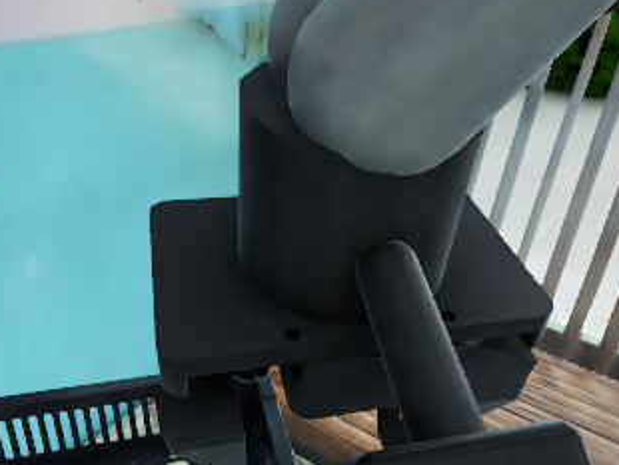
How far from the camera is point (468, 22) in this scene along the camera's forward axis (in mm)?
91

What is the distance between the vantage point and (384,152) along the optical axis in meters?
0.106

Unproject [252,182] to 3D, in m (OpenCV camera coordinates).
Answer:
(-0.012, -0.010, 0.128)

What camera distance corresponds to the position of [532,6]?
0.089 m

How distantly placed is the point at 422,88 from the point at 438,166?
0.021 metres

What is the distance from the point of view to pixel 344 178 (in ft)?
0.371

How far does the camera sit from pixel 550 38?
0.093 metres

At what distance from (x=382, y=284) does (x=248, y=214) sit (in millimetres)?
38

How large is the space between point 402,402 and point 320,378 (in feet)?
0.120

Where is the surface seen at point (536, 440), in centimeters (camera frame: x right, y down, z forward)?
(3.8, 3.5, 9.0)

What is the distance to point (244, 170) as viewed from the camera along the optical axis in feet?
0.426

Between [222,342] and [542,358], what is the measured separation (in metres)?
0.852

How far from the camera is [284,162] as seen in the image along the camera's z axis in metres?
0.117

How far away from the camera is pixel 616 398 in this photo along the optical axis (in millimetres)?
789

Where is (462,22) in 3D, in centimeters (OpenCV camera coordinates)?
(2.4, -3.2, 9.2)

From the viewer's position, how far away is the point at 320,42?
0.343ft
